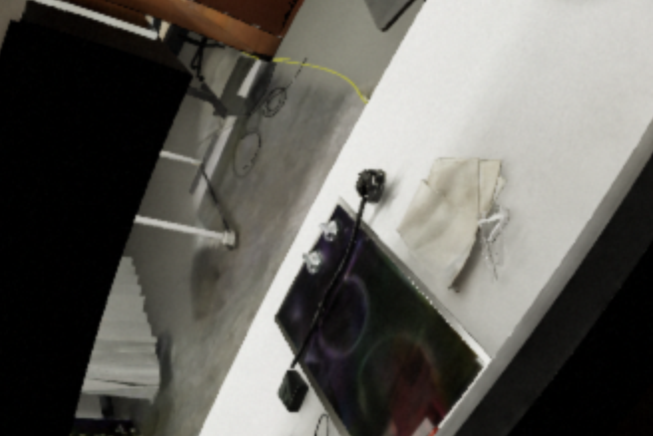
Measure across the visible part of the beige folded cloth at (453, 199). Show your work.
True size ~ 18.2 cm
Endpoints: (425, 266), (472, 157)
Size in the image = sqrt((472 - 425)**2 + (266 - 157)**2) = 119 px
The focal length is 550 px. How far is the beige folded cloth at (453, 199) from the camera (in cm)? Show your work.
Depth = focal length * true size / size in the image = 550 * 18.2 / 119 = 84.1 cm
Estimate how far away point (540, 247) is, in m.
0.707
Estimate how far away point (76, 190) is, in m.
0.275
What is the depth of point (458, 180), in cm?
82.0
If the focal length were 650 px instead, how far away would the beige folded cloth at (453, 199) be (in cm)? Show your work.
Depth = focal length * true size / size in the image = 650 * 18.2 / 119 = 99.4 cm
